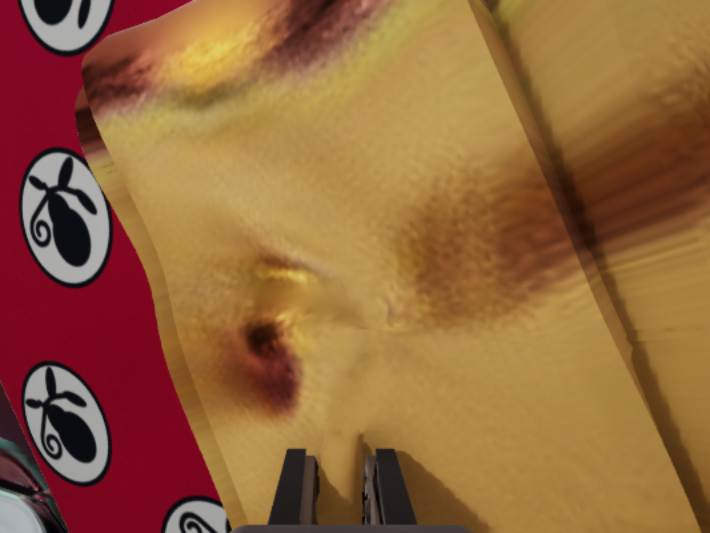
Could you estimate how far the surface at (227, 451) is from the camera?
Close to 17.2 centimetres.
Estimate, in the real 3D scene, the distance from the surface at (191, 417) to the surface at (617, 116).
About 14.2 centimetres.
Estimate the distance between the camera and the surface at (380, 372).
Roughly 14.5 centimetres from the viewpoint.
